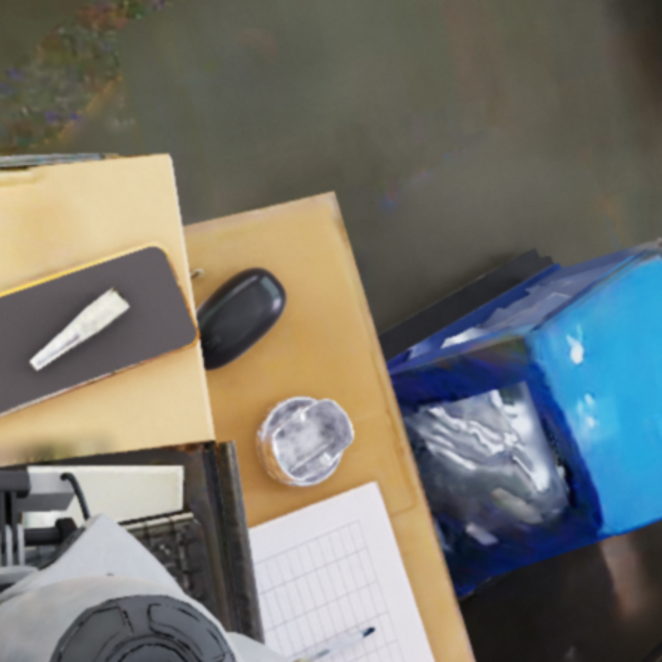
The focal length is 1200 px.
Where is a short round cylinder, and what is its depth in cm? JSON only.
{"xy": [305, 427], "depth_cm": 108.3}
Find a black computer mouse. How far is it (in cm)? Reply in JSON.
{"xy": [234, 331], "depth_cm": 104.9}
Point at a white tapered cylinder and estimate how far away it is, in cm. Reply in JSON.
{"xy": [87, 322], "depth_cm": 81.5}
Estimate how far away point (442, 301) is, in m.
1.818
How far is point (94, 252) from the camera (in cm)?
85.3
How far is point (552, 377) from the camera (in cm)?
135.4
